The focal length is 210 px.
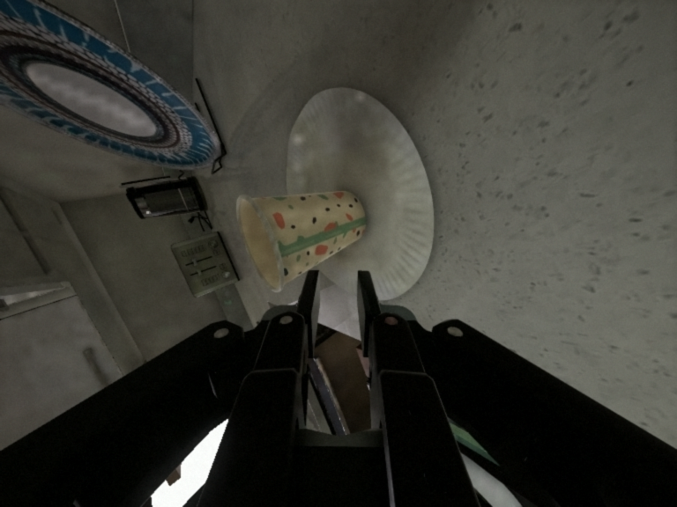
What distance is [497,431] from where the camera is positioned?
5.8 centimetres

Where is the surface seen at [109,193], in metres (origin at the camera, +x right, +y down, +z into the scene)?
(-1.063, -0.281, 0.981)

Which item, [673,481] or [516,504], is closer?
[673,481]

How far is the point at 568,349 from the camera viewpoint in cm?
13.6

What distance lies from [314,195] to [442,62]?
0.131 meters

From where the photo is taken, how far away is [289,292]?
529 mm

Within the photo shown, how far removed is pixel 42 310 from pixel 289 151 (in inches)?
40.32

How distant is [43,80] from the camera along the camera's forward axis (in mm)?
374

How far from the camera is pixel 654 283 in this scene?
10.1 cm

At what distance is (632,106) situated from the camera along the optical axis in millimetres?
89

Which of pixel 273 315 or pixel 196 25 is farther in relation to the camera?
pixel 196 25

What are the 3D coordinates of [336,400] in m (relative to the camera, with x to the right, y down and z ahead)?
(-0.009, 0.604, 0.864)

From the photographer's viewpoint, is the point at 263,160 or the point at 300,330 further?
the point at 263,160

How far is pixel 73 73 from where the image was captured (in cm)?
35.4

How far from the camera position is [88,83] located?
370 mm

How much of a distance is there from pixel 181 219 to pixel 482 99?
55.28 inches

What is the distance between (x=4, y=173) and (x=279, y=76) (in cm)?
101.6
